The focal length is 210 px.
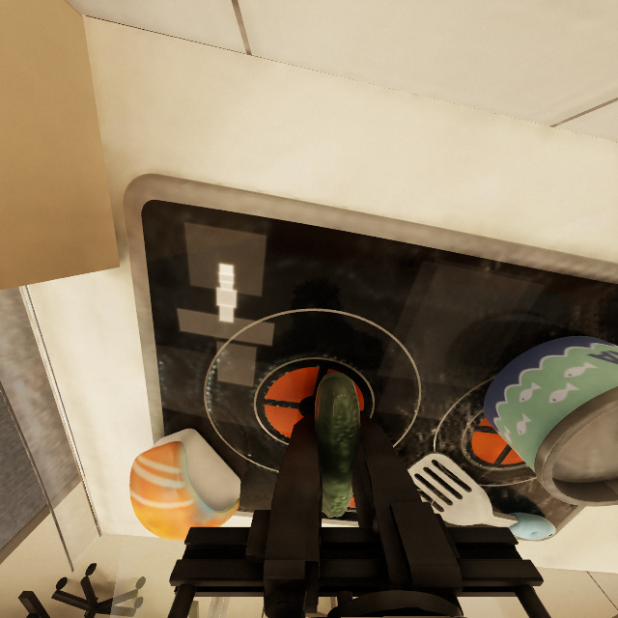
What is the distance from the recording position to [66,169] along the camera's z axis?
0.061 m

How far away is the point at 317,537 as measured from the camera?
0.056m

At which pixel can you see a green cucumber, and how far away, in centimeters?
(343, 430), 7.8 centimeters

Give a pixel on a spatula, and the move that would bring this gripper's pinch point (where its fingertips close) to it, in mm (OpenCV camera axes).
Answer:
[540,527], offset (131, 75, 26)

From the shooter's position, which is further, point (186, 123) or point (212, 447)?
point (212, 447)

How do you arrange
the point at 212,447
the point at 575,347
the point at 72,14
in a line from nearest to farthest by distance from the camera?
the point at 72,14
the point at 575,347
the point at 212,447

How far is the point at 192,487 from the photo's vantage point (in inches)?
3.67

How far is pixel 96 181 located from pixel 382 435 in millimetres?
142

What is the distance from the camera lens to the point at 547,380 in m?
0.082

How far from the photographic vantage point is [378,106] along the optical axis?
66 millimetres

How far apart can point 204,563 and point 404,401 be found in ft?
0.307

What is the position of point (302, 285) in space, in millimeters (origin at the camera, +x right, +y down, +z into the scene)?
(-3, -9, 83)

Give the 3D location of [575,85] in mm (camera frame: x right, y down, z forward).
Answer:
(68, -57, 53)

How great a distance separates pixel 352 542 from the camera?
6.2 centimetres

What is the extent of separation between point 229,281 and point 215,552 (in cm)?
8.6

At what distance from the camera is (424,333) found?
9.1 cm

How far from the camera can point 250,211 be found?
2.88 inches

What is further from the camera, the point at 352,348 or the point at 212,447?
the point at 212,447

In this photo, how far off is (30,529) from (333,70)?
0.492 metres
